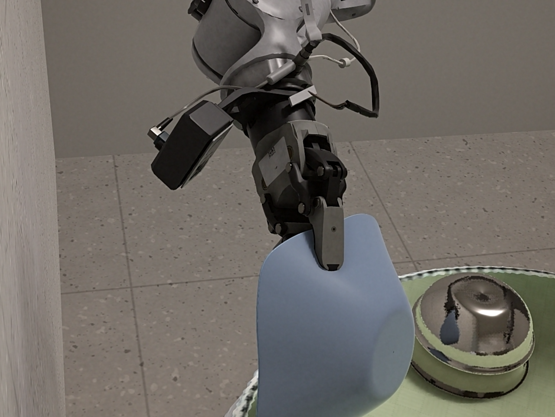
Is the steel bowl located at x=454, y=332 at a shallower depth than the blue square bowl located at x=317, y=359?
no

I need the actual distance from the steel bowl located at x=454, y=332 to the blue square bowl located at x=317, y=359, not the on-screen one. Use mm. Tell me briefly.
Estimated: 211 millimetres.

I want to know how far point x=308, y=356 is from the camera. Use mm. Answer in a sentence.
It's 628 millimetres away.

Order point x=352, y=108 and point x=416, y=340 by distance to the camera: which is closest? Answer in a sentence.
The closer one is point x=352, y=108.

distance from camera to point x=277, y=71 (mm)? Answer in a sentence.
The depth is 678 millimetres.

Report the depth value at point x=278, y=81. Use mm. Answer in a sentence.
The depth is 694 millimetres.

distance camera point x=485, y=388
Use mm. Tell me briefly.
808 millimetres.

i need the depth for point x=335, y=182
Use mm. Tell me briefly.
Roughly 645 millimetres from the viewpoint.

